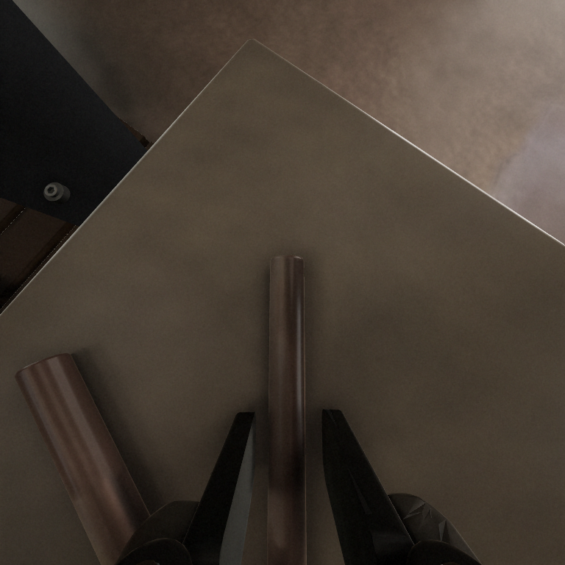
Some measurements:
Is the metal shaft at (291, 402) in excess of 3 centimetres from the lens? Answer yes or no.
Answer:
yes
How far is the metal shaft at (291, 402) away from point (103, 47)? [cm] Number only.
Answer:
168.2
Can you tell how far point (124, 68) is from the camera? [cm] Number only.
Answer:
88.5
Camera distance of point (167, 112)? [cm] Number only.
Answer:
86.3
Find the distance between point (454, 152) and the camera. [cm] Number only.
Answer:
84.8
